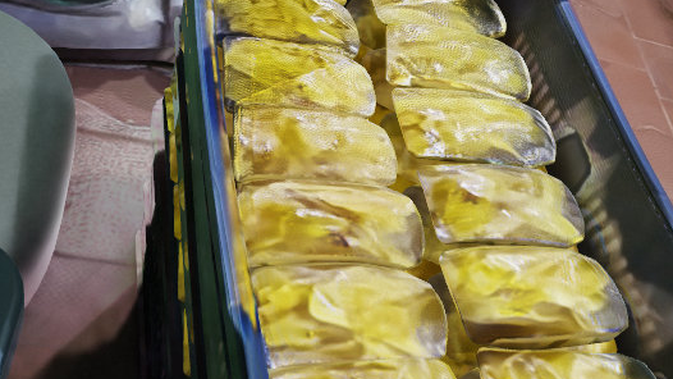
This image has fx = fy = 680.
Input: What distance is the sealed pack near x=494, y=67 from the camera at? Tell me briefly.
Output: About 72.2 cm from the camera.
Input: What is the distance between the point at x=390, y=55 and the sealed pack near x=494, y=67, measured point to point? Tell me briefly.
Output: Around 11.6 cm.
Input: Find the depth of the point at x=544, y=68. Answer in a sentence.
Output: The camera is 75.6 cm from the point at x=544, y=68.
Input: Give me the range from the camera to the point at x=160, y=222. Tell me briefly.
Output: Roughly 80.1 cm.
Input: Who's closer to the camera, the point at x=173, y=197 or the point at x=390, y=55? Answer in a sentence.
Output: The point at x=390, y=55 sits closer.
